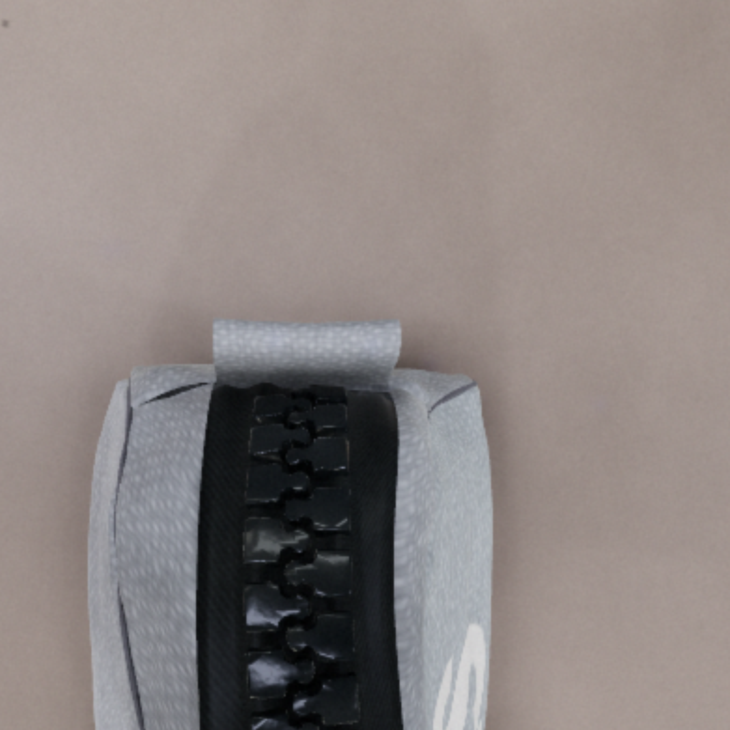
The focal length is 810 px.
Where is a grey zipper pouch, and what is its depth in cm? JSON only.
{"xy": [331, 536], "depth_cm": 10.8}
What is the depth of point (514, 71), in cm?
17.8
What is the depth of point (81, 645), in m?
0.196
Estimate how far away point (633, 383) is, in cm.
18.8
